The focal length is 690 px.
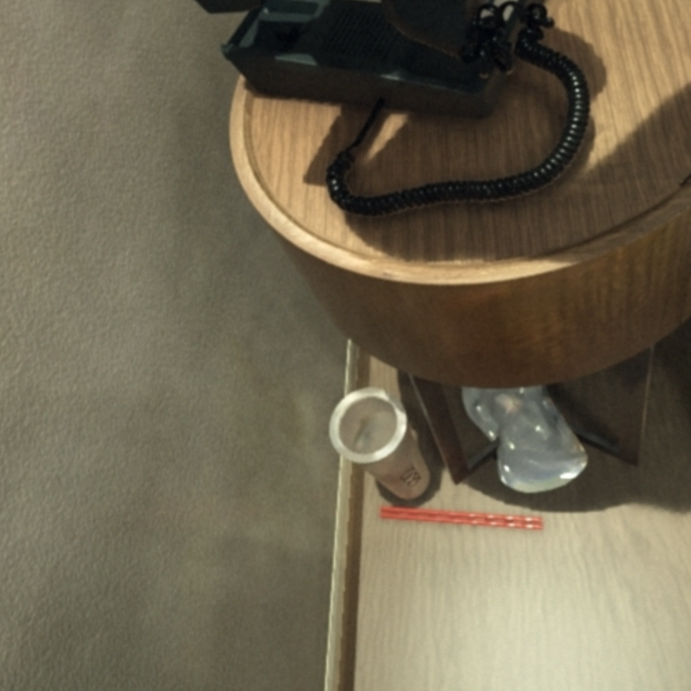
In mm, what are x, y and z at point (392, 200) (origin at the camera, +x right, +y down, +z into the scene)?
(30, -93, 443)

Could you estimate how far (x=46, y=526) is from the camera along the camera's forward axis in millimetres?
405

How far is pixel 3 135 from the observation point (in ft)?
1.30

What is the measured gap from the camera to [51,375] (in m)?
0.42

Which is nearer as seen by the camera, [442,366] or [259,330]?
[442,366]

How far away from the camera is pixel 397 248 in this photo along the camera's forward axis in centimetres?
44.2

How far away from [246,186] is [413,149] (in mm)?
123

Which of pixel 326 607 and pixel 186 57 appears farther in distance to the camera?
pixel 326 607

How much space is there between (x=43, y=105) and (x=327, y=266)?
202 millimetres

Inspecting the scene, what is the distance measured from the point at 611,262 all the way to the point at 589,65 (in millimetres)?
157

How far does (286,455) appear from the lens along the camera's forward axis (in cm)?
74.2

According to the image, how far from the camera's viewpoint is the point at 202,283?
60.2 centimetres

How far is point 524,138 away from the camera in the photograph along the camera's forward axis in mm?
452

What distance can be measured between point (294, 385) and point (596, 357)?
14.65 inches

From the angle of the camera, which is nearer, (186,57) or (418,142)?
(418,142)

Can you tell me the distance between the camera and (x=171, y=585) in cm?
51.9

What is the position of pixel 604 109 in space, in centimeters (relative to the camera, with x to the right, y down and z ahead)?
(16.8, -15.3, 44.3)
